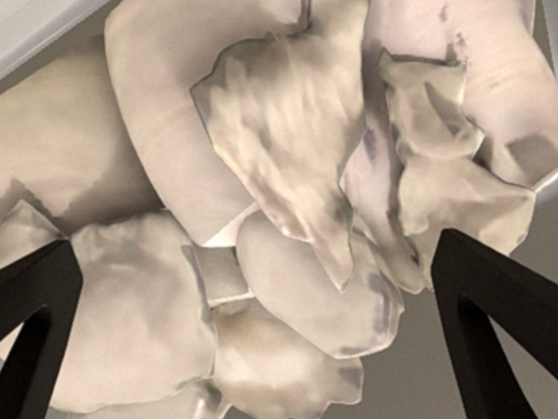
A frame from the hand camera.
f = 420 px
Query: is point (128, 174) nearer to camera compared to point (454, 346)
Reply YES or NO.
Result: NO.
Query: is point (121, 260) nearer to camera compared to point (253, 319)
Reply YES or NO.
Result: YES.
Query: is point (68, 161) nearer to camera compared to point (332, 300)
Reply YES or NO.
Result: YES.
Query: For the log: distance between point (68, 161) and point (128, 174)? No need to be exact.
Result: 0.02 metres.
